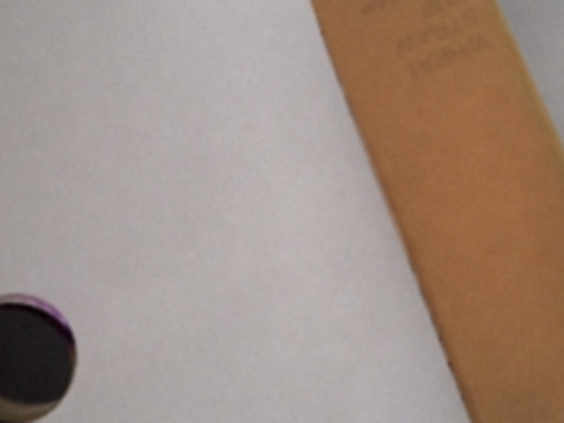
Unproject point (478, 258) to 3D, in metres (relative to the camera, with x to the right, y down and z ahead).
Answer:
(0.070, 0.017, 0.636)

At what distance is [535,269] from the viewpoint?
24.84 inches

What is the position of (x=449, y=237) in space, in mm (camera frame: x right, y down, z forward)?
(60, 9, 640)

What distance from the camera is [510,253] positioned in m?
0.634

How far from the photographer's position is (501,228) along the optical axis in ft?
2.091

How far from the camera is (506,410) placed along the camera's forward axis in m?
0.619

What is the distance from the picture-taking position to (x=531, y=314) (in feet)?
2.056

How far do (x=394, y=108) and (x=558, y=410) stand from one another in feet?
0.414

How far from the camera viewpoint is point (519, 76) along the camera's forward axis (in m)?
0.652

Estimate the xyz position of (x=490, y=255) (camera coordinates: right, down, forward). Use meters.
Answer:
(0.074, 0.016, 0.635)

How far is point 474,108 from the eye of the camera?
65.1 centimetres

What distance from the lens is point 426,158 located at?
0.649 metres

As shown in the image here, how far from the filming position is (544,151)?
64.3 cm
